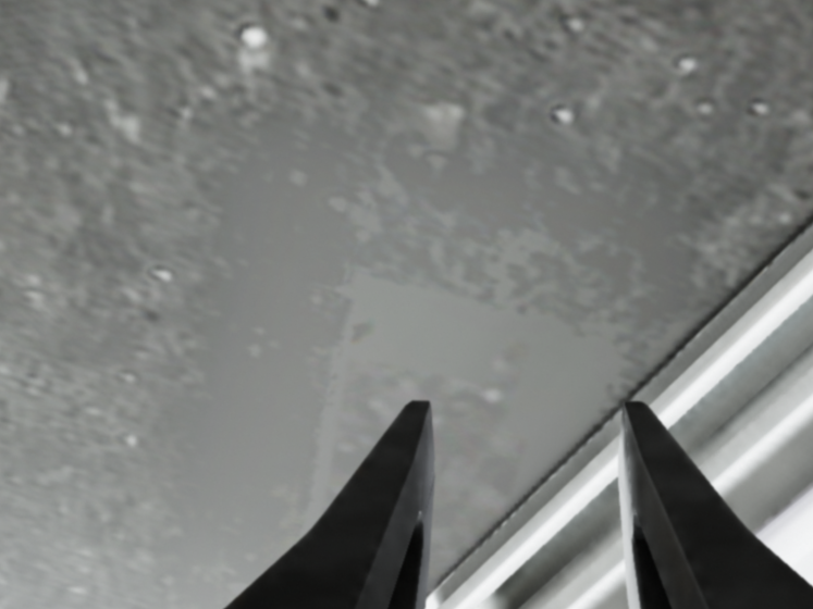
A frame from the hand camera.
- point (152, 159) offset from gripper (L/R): Left: 9.6 cm
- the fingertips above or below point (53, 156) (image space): Below
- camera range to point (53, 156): 20.7 cm
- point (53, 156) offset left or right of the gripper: Left: 12.1 cm
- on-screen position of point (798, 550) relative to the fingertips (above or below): Below
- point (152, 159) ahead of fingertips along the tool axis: 10.0 cm
